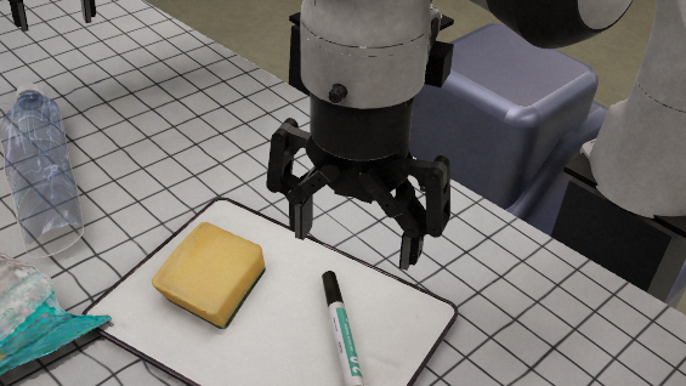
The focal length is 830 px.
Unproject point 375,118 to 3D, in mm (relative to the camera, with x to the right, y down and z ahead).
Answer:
(22, -51, 566)

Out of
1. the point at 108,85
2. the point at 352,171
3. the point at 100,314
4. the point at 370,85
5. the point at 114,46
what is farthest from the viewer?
the point at 114,46

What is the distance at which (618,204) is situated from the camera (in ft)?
3.267

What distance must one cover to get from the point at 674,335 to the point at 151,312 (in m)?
0.526

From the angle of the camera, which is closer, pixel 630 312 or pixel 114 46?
pixel 630 312

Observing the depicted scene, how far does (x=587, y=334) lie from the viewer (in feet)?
2.731

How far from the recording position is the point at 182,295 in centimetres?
77.9

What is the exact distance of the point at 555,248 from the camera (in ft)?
3.049

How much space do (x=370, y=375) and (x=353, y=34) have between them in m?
0.360

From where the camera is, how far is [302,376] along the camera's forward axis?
2.473 ft

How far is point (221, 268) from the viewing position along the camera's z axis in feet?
2.662

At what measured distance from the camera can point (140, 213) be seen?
915 mm

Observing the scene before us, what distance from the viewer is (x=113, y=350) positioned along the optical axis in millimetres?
765

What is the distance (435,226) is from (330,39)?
0.175m

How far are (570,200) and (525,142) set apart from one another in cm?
11.0

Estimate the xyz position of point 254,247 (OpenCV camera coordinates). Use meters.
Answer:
(-0.090, 0.055, 0.838)

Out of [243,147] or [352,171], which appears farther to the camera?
[243,147]
